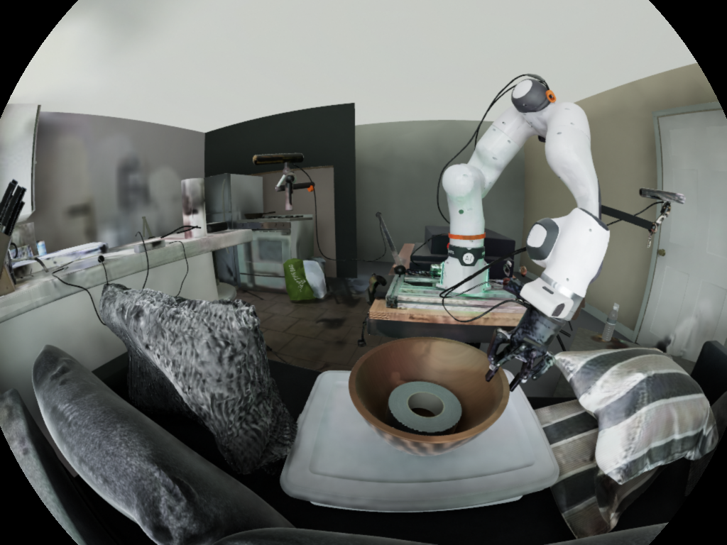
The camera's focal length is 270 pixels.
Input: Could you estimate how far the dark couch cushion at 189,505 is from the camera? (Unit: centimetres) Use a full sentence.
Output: Looking through the camera, the dark couch cushion at 189,505 is about 15.2 cm away.
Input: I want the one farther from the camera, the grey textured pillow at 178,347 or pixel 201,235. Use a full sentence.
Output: Of the grey textured pillow at 178,347 and pixel 201,235, the one sitting further away is pixel 201,235.
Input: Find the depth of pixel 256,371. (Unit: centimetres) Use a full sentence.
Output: Looking through the camera, pixel 256,371 is about 34.7 cm away.
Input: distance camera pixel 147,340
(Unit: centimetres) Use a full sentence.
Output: Pixel 147,340 has a depth from the camera of 32.2 cm.
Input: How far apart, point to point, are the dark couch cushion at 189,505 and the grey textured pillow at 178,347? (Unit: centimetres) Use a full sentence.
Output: The grey textured pillow at 178,347 lies at a distance from the dark couch cushion at 189,505 of about 22.0 cm.
